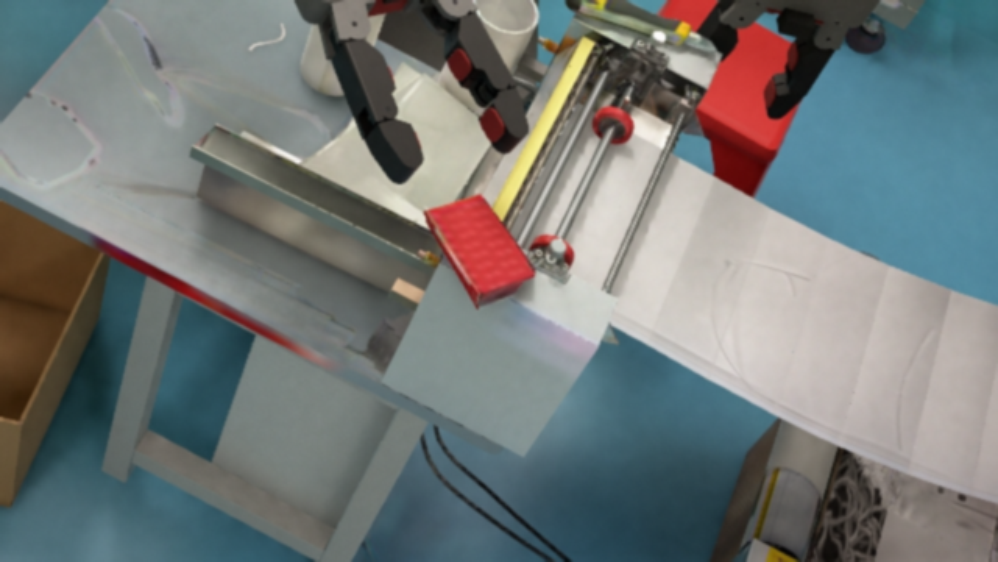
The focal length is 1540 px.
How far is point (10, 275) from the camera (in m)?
2.293
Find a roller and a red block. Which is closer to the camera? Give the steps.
Roller: pixel (608, 128), depth ≈ 184.1 cm
Red block: pixel (470, 233), depth ≈ 159.4 cm
Comparison: 159.4 < 184.1
Closer to the camera: red block
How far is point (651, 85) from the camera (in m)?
1.887
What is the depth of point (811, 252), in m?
1.875
